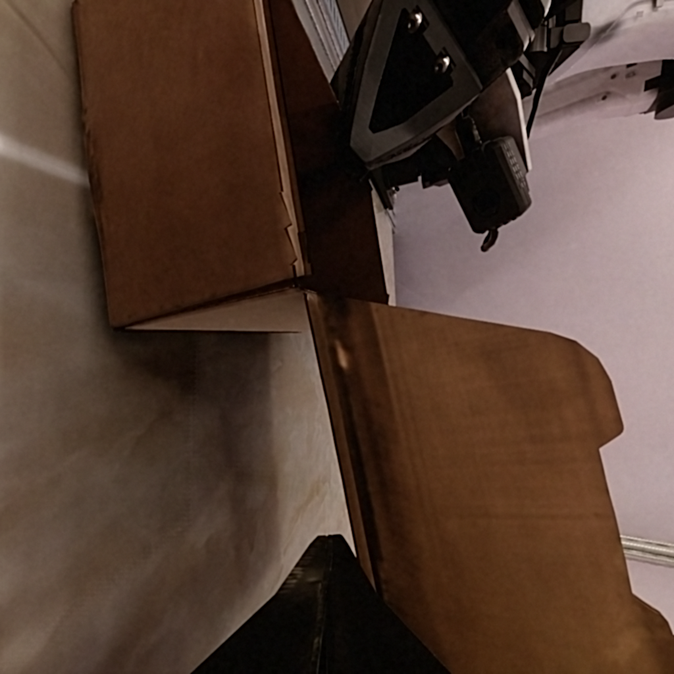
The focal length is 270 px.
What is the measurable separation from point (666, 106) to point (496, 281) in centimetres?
36.4

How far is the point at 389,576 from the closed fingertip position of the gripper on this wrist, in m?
0.029

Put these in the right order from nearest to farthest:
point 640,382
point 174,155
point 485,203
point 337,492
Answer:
1. point 174,155
2. point 485,203
3. point 337,492
4. point 640,382

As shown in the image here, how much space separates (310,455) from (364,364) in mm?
183

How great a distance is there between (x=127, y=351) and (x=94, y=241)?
0.036 m

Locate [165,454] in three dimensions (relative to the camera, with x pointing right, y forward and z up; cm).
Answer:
(-6.6, 10.3, -4.5)

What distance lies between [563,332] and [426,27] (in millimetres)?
675

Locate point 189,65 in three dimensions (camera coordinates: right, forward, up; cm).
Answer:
(-3.6, 6.5, 6.6)

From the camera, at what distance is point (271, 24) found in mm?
63

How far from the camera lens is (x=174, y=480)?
0.347ft

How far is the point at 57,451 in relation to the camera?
2.93 inches

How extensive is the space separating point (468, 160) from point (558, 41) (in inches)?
5.69

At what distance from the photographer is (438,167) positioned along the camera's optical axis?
0.427m

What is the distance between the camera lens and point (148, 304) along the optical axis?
7.0 cm

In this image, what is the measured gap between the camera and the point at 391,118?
0.159m

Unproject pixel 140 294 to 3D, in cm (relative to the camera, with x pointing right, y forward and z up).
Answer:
(-5.2, 7.1, 1.1)

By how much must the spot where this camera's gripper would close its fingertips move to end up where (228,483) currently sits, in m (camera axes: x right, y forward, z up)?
(-0.052, 0.056, -0.008)

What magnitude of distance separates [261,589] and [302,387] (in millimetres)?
119

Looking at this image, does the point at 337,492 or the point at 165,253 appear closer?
the point at 165,253

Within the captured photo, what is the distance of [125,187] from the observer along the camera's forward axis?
73 millimetres

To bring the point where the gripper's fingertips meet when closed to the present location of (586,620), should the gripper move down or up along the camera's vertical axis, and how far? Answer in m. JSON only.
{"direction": "up", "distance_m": 0.018}

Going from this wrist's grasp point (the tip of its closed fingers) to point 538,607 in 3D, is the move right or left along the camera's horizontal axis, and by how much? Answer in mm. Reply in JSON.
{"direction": "right", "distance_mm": 36}

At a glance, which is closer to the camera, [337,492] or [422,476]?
[422,476]

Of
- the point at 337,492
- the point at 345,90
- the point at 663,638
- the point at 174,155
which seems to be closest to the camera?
the point at 663,638

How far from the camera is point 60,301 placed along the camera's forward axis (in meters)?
0.076

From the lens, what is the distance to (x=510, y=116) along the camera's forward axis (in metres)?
0.163

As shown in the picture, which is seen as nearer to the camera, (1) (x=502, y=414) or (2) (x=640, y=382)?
(1) (x=502, y=414)
